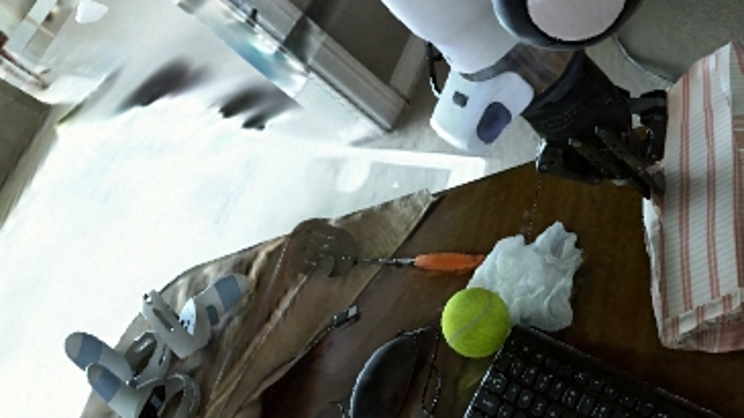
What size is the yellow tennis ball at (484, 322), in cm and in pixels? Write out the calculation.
Physical size ≈ 6.4 cm
Endpoints: (442, 322), (511, 322)
Size in the image = 511 − 442 = 69 px
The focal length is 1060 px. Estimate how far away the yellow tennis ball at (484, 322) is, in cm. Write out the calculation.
Distance = focal length × physical size ÷ size in the image = 1060 × 6.4 ÷ 69 = 98.3 cm
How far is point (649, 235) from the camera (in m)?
0.955
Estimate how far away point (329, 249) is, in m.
1.272
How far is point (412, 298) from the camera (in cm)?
114.2
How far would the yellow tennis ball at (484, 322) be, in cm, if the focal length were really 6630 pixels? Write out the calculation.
Distance = focal length × physical size ÷ size in the image = 6630 × 6.4 ÷ 69 = 615.0 cm
